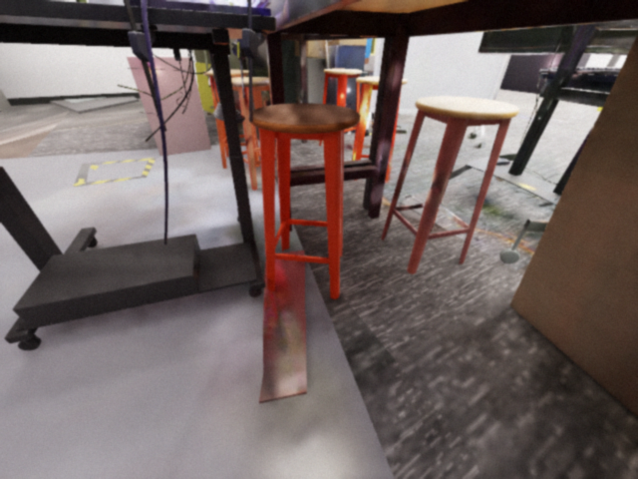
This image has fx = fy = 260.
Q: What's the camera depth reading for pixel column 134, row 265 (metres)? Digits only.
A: 0.906
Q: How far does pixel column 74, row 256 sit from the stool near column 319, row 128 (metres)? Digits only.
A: 0.984
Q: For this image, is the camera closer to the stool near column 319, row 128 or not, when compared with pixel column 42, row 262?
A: yep
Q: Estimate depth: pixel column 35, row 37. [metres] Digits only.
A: 0.655
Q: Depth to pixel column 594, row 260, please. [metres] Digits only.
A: 0.700
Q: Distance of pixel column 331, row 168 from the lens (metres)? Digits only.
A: 0.760
